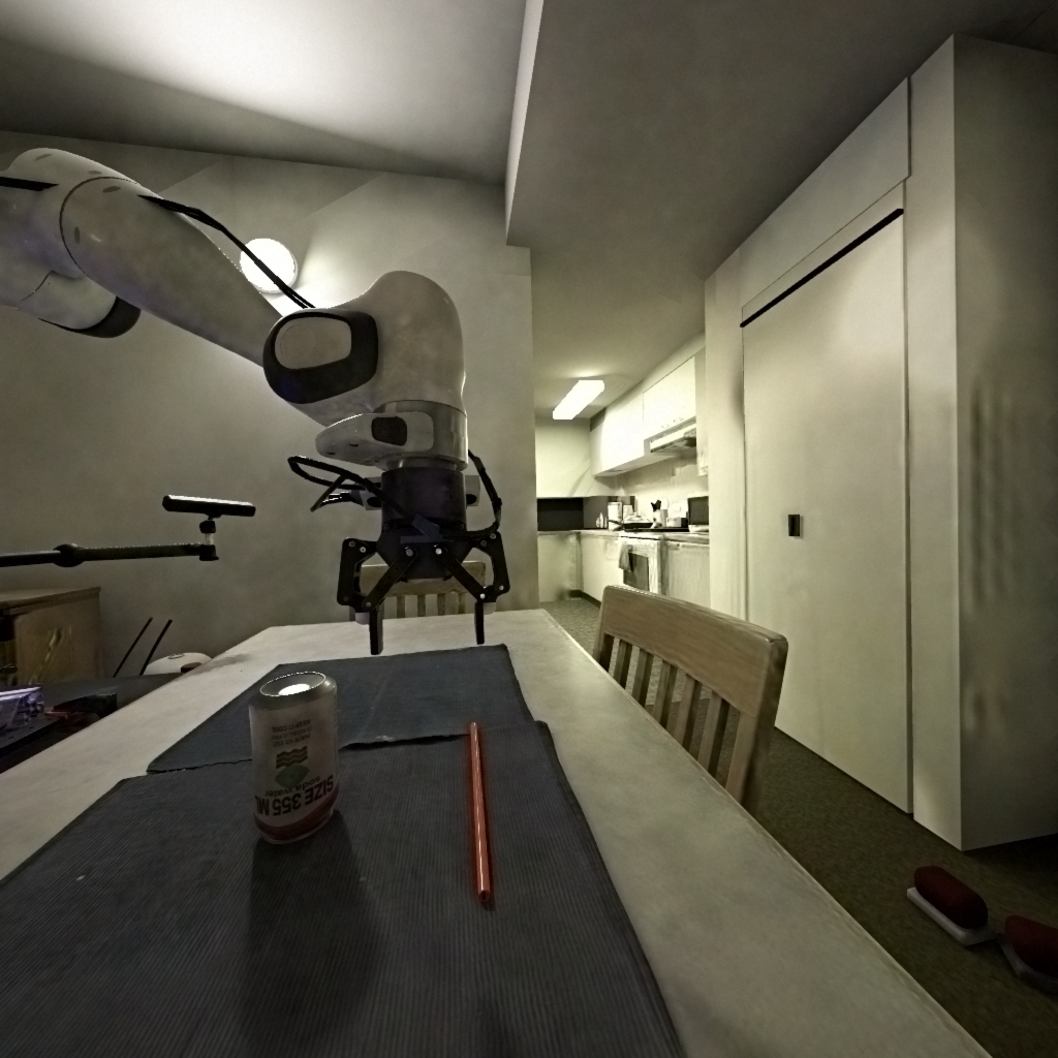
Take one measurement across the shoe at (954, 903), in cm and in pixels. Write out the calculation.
True size ≈ 11.6 cm
Edge pixels: (938, 923), (969, 887)
Apparent size = √((969 − 938)² + (923 − 887)²) = 48 px
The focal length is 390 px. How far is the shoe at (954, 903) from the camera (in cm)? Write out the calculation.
Depth = focal length × true size ÷ apparent size = 390 × 11.6 ÷ 48 = 94.2 cm
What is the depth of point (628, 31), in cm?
110.1
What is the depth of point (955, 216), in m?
1.130
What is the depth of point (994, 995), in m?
0.813
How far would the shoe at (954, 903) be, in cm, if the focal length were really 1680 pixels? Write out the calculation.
Depth = focal length × true size ÷ apparent size = 1680 × 11.6 ÷ 48 = 406.0 cm
